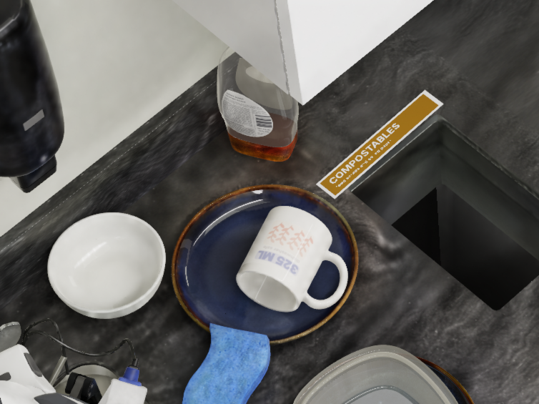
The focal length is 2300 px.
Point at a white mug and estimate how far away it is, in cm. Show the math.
Pixel: (294, 237)
Edge pixels: (253, 242), (344, 289)
Apparent size = √((344 − 253)² + (289 − 242)²) = 102 px
Physical size ≈ 11.9 cm
Depth = focal length × physical size ÷ apparent size = 2300 × 11.9 ÷ 102 = 268.3 cm
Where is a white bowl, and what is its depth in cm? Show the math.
Pixel: (97, 274)
Edge pixels: (67, 305), (148, 223)
Apparent size = √((148 − 67)² + (305 − 223)²) = 115 px
Physical size ≈ 14.0 cm
Depth = focal length × physical size ÷ apparent size = 2300 × 14.0 ÷ 115 = 280.0 cm
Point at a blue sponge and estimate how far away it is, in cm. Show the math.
Pixel: (226, 386)
Edge pixels: (198, 368), (255, 389)
Apparent size = √((255 − 198)² + (389 − 368)²) = 61 px
Physical size ≈ 6.8 cm
Depth = focal length × physical size ÷ apparent size = 2300 × 6.8 ÷ 61 = 256.4 cm
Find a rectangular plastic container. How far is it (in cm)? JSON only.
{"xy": [389, 365], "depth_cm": 258.9}
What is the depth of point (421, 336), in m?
2.660
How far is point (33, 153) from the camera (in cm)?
239.2
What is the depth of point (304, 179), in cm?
278.8
